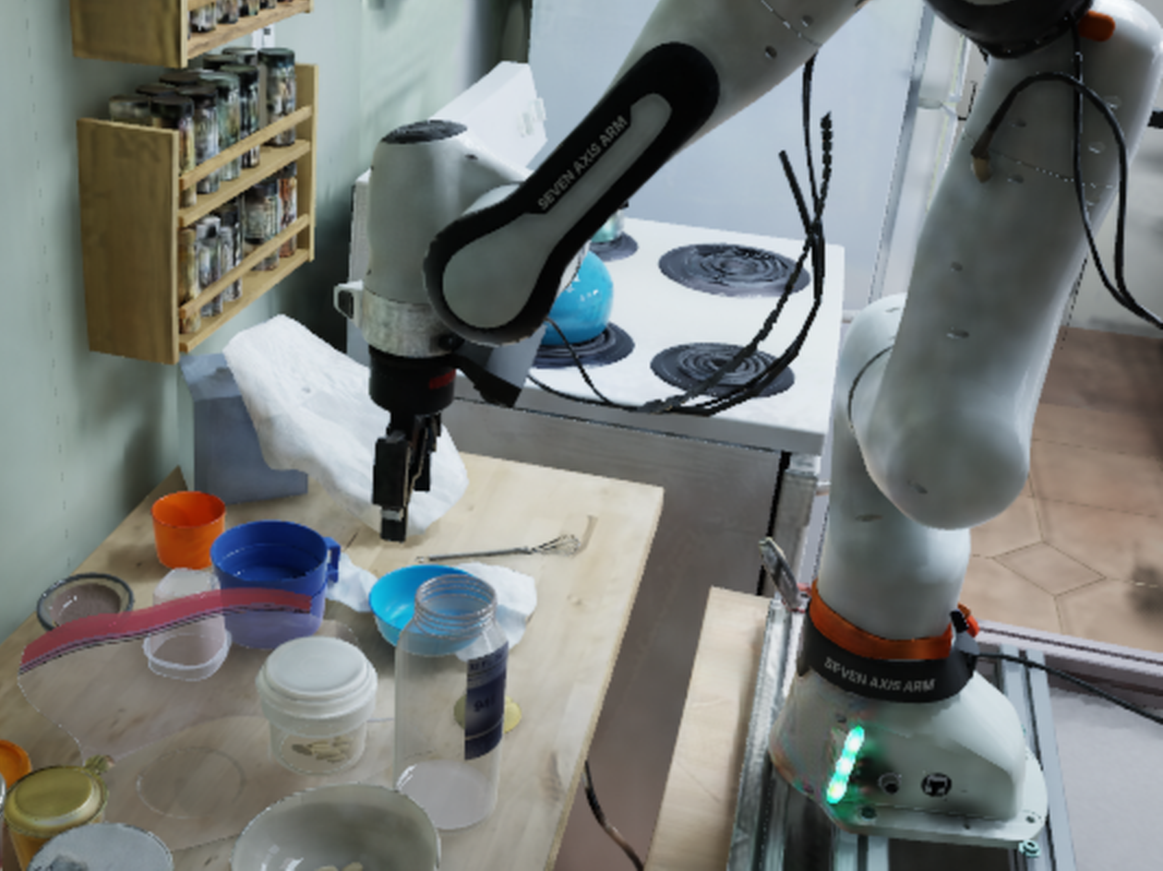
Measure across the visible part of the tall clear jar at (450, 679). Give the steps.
Physical size ≈ 20.1 cm
Endpoints: (446, 835), (454, 574)
Size in the image = √((454 - 446)² + (835 - 574)²) = 261 px
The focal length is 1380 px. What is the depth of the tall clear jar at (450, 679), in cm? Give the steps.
Depth = focal length × physical size / size in the image = 1380 × 20.1 / 261 = 106.3 cm
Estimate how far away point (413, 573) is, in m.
1.324
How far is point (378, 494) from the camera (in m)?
1.139
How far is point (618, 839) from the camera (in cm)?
151.2
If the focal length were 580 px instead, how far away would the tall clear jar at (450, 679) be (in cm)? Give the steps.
Depth = focal length × physical size / size in the image = 580 × 20.1 / 261 = 44.7 cm
